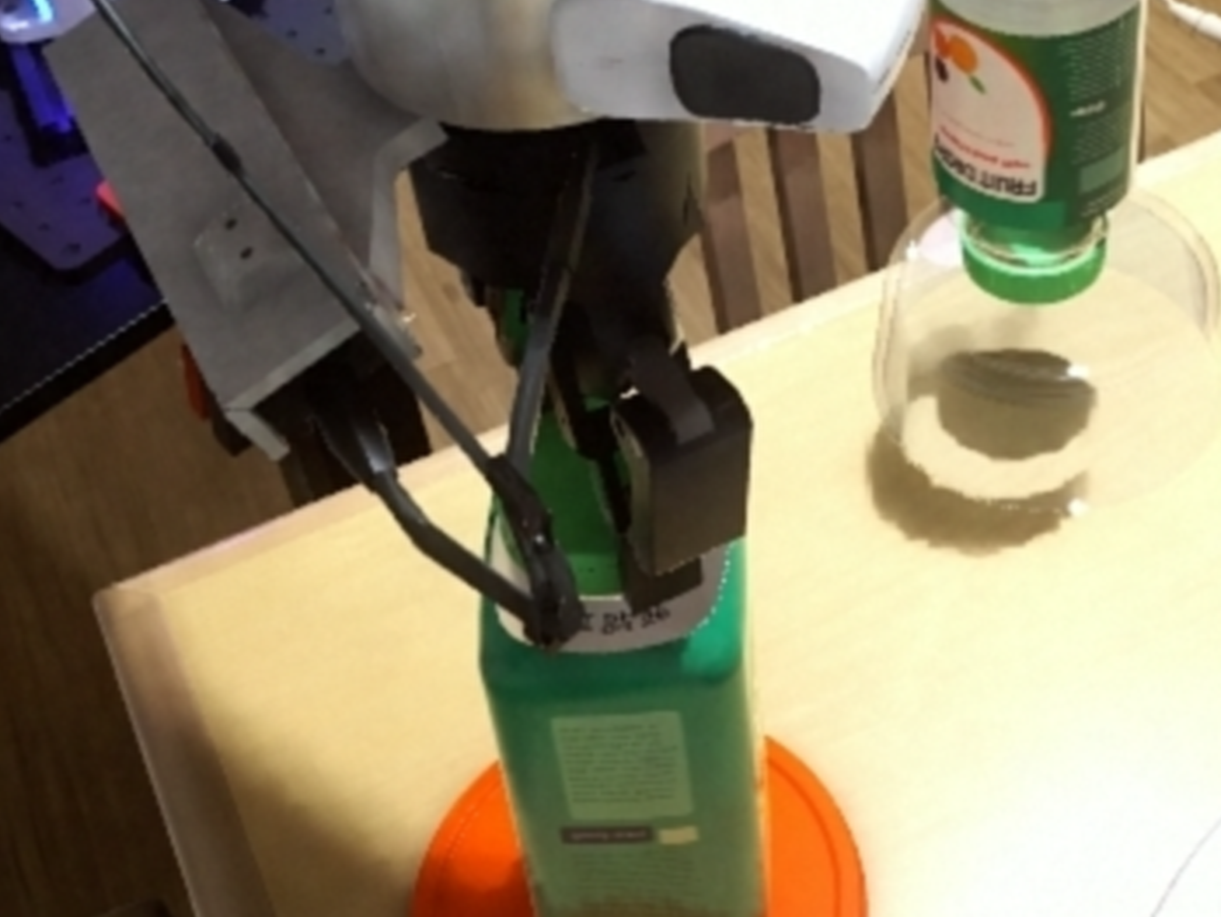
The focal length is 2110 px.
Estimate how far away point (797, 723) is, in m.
0.788
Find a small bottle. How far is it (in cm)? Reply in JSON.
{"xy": [999, 106], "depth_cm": 76.1}
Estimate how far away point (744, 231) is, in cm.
103.1
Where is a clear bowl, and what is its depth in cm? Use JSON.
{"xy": [1132, 416], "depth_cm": 82.2}
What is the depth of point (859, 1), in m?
0.433
